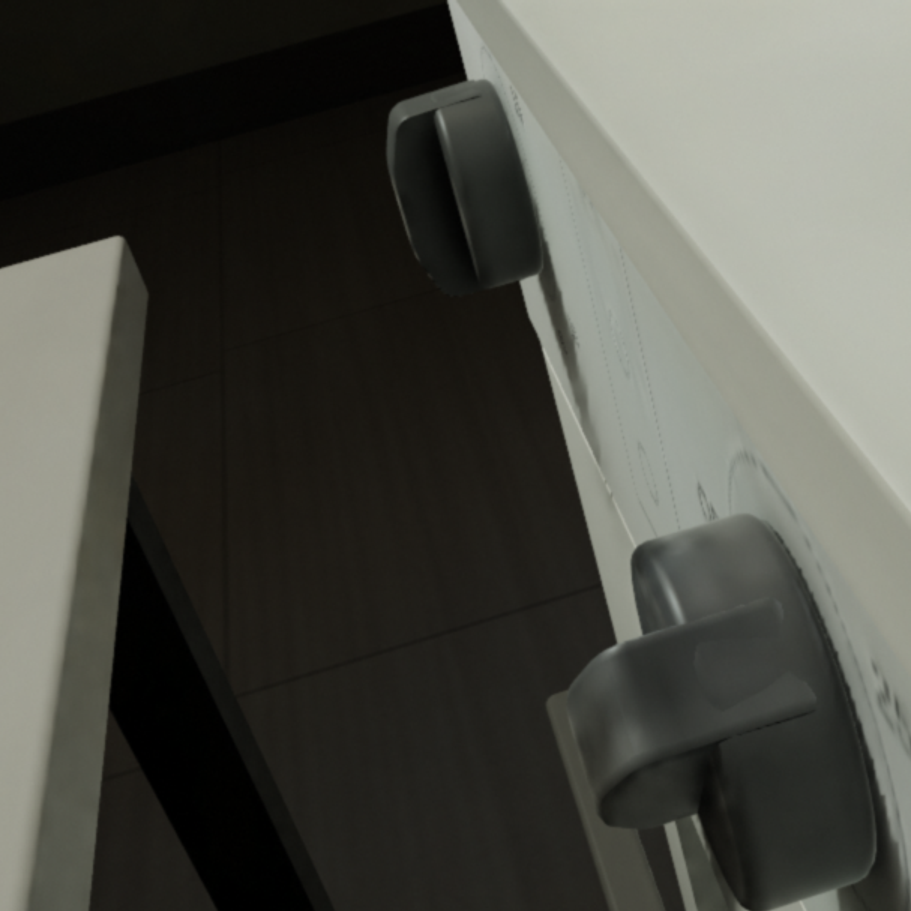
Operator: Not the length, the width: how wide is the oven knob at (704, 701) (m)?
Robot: 0.027
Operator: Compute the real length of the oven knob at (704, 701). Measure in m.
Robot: 0.039
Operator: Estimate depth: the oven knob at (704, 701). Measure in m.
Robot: 0.133
